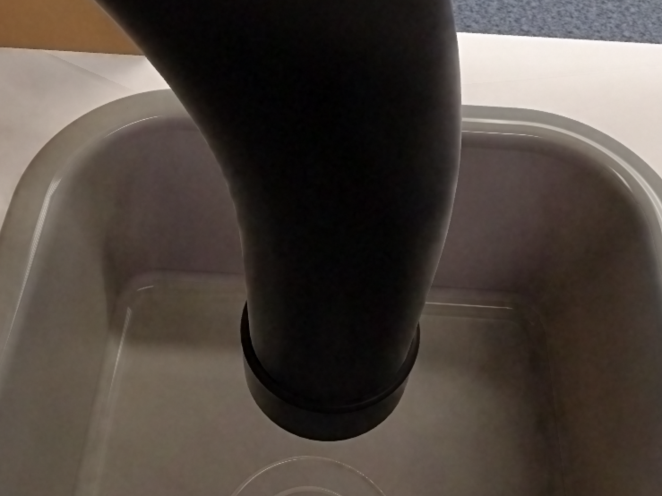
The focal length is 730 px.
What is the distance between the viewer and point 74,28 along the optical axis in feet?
0.699

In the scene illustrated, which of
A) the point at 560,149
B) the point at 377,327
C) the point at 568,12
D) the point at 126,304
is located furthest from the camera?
the point at 568,12

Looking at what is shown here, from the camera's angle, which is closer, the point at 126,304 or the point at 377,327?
the point at 377,327

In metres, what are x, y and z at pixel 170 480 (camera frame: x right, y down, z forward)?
(-0.048, 0.069, 0.215)

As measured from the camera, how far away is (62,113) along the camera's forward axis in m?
0.208

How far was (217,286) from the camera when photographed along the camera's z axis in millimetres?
249

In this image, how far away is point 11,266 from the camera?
173 mm

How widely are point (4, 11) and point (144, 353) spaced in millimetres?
112

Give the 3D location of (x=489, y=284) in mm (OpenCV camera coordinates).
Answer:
(53, 12, 247)

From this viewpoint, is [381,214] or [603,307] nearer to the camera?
[381,214]

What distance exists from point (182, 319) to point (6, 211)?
0.247 feet

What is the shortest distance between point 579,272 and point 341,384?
164 millimetres

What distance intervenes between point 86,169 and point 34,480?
8.2 cm

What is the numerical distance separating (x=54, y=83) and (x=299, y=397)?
0.166 m

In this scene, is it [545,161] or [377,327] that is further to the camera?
[545,161]

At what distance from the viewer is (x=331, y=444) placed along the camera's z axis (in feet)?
0.733

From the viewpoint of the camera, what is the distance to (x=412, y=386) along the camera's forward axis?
0.235 meters

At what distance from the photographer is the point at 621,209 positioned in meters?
0.201

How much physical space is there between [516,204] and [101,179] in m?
0.122

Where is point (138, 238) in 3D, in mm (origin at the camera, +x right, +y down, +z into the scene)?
(-62, -3, 233)

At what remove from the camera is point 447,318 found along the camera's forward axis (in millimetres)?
249

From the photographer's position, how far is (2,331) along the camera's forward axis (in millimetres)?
165

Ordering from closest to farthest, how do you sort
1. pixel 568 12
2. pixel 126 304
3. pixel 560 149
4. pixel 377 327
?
1. pixel 377 327
2. pixel 560 149
3. pixel 126 304
4. pixel 568 12
